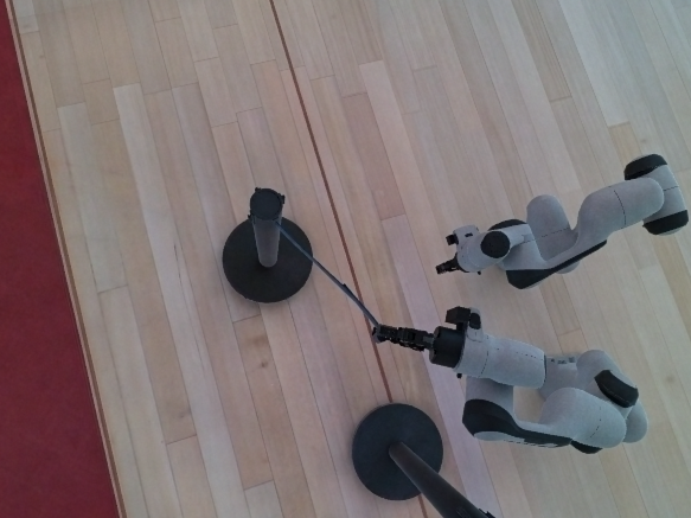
What depth would a depth sensor at the camera report for the black stanchion @ (268,268)? A rough figure will do.
6 feet, roughly.
What depth would a depth sensor at the camera report for the point at (659,334)? A rough figure will do.
6 feet, roughly.
What depth would a depth sensor at the camera report for the point at (595,174)? A rough figure will do.
7 feet, roughly.
What depth would a depth sensor at the camera report for the point at (308,213)? A rough figure will do.
6 feet, roughly.
What depth would a depth sensor at the camera report for the point at (596,11)? A rough figure will do.
7 feet, roughly.
What depth would a depth sensor at the camera report for the point at (401,223)? A rough figure will do.
6 feet, roughly.
How far from the camera would you say the point at (126,292) is? A rough figure will do.
The camera is 6 feet from the point at (126,292).
